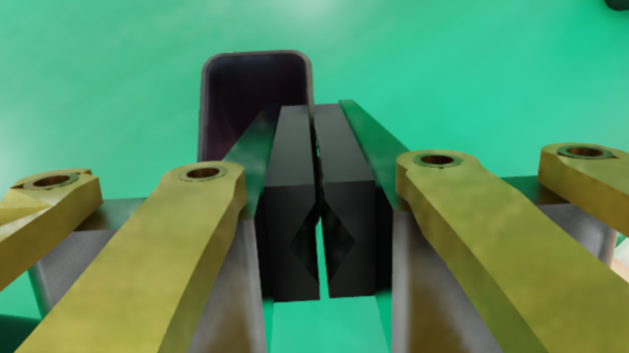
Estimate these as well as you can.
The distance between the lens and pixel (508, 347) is 2.8 centimeters.
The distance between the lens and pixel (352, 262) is 6.9 centimeters.
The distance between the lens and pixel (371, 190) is 6.5 centimeters.
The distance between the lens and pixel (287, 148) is 8.4 centimeters.
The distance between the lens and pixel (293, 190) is 6.5 centimeters.
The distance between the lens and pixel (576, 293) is 2.7 centimeters.
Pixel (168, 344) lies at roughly 2.6 centimeters from the camera.
